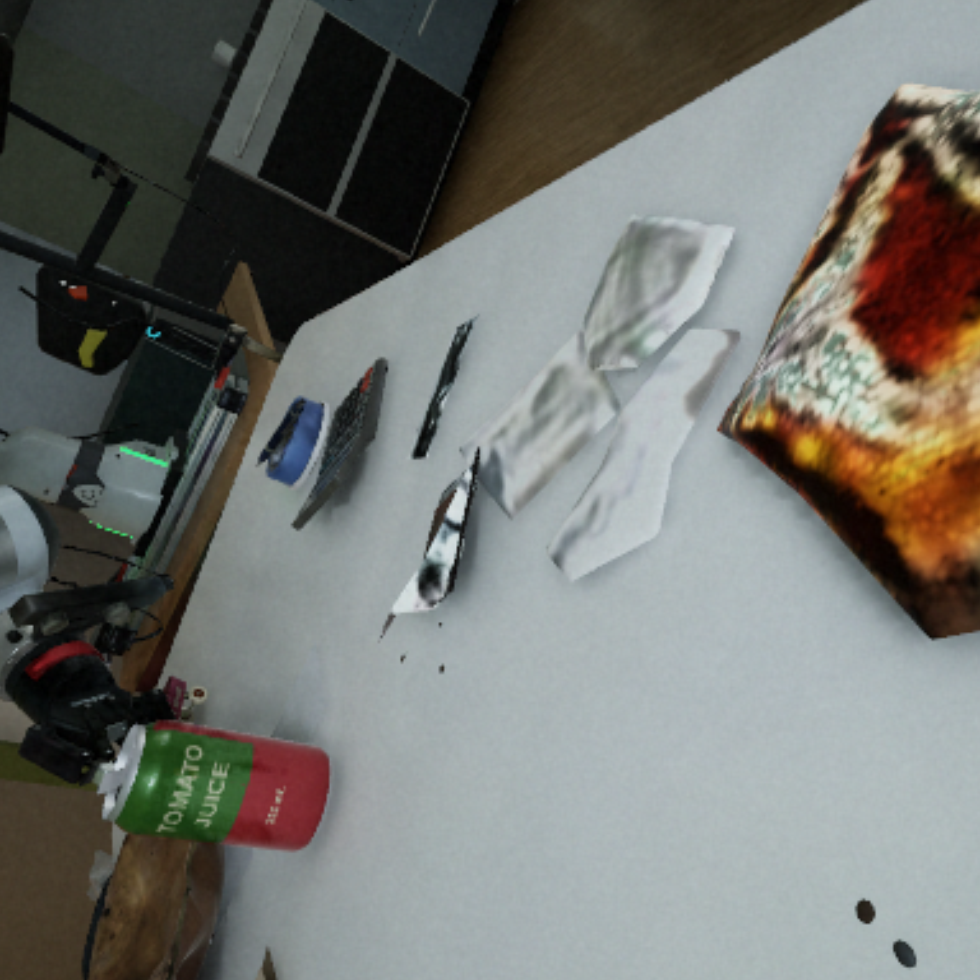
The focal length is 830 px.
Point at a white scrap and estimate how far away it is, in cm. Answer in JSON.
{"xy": [667, 404], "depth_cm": 35.8}
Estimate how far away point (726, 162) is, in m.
0.40
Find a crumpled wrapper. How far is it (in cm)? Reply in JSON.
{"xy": [442, 557], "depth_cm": 47.4}
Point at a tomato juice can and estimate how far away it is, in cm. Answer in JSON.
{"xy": [289, 789], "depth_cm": 51.2}
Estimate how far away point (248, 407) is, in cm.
136.3
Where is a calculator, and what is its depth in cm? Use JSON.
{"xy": [368, 394], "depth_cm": 73.4}
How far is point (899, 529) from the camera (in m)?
0.22
